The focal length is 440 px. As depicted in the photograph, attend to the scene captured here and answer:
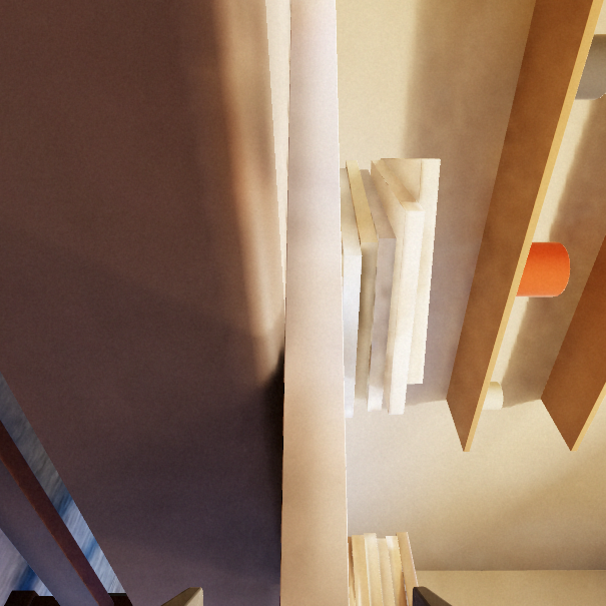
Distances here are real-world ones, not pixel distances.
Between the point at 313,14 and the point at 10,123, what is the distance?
0.432 ft

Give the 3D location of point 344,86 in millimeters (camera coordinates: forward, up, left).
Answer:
(1128, 556, -107)

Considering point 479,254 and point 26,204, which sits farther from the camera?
point 479,254

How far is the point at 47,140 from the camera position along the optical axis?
0.095 metres

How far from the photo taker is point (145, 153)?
0.316ft

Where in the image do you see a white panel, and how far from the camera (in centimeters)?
(314, 422), 12.7 centimeters

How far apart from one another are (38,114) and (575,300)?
1.696 m

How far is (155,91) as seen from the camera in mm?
89

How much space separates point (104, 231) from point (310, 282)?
0.201 feet

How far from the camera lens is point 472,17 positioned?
1.036 metres

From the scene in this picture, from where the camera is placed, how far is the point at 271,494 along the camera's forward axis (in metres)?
0.167

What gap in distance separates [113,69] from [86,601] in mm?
1373

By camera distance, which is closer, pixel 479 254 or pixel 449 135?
pixel 449 135

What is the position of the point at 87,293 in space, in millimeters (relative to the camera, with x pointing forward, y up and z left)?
(117, 2, 57)

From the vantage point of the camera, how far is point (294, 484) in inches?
4.80

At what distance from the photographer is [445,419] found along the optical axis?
1814 mm

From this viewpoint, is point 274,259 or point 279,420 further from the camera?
point 279,420

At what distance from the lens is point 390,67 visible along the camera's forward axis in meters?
1.100
